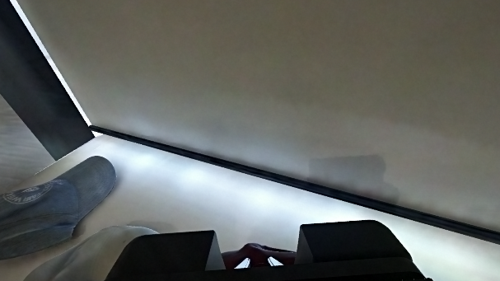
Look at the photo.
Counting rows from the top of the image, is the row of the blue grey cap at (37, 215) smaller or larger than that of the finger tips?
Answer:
Smaller.
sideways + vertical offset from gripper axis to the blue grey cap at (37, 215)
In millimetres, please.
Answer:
Left: 354 millimetres; down: 116 millimetres.
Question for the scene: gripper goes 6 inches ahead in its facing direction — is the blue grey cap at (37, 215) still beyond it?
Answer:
Yes.
